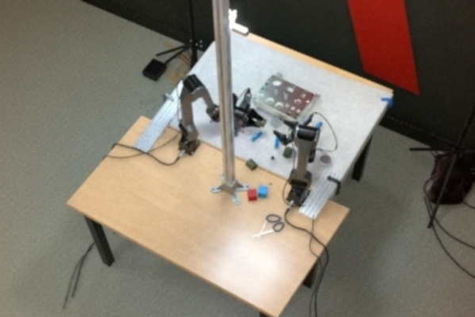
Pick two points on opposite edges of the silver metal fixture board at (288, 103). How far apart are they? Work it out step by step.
Physical span ~ 25.4 cm
Edge pixels: (261, 88), (306, 113)
Span in the image = sqrt((306 - 261)**2 + (113 - 88)**2) = 51 px
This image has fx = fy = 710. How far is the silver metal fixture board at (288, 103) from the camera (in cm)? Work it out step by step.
Depth = focal length * physical span / span in the image = 710 * 25.4 / 51 = 353.6 cm
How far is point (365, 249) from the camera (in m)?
3.876
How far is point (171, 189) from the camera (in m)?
3.326
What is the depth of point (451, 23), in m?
3.418
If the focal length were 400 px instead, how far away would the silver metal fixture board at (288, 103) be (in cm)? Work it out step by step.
Depth = focal length * physical span / span in the image = 400 * 25.4 / 51 = 199.2 cm
